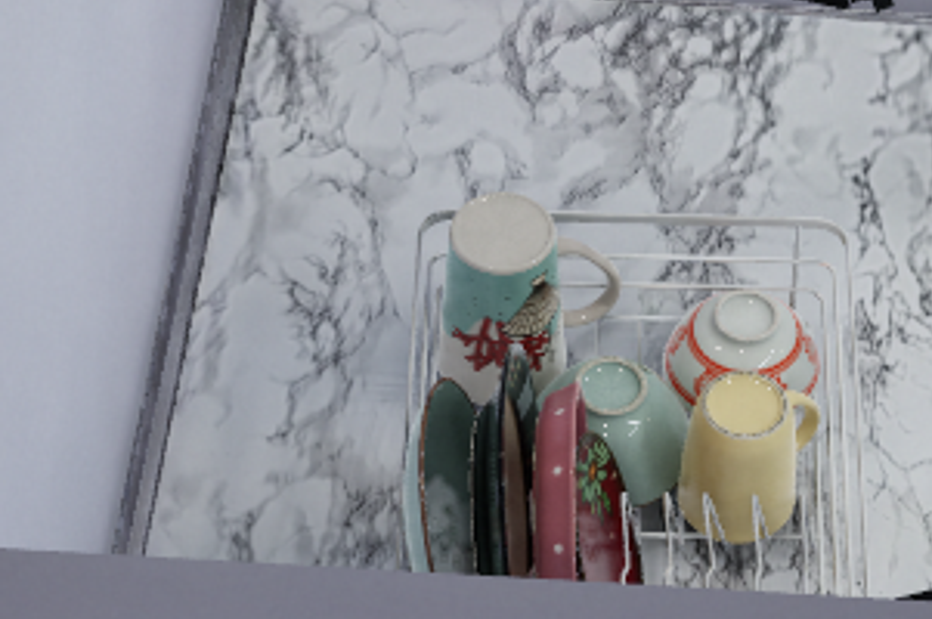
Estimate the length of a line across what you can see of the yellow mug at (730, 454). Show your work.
Physical size ≈ 8.2 cm
Opposite edges: (684, 440), (795, 474)
Size in pixels = √((795 − 684)² + (474 − 440)²) = 116 px
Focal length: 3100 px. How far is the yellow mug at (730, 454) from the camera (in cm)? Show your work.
Depth = focal length × physical size / size in pixels = 3100 × 8.2 / 116 = 219.1 cm
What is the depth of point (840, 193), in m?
2.409
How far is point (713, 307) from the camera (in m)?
2.221
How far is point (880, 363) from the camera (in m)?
2.297
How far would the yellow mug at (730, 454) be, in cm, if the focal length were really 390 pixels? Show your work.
Depth = focal length × physical size / size in pixels = 390 × 8.2 / 116 = 27.6 cm
